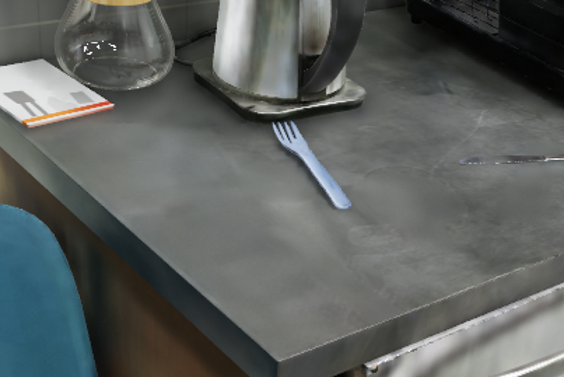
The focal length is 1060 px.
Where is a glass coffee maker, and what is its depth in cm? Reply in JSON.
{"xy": [116, 31], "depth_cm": 114.7}
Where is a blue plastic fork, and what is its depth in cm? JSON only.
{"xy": [326, 180], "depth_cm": 107.5}
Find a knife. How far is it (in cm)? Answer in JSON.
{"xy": [498, 159], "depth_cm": 118.3}
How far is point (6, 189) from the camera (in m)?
1.18
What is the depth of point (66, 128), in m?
1.10
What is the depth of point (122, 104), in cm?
116.4
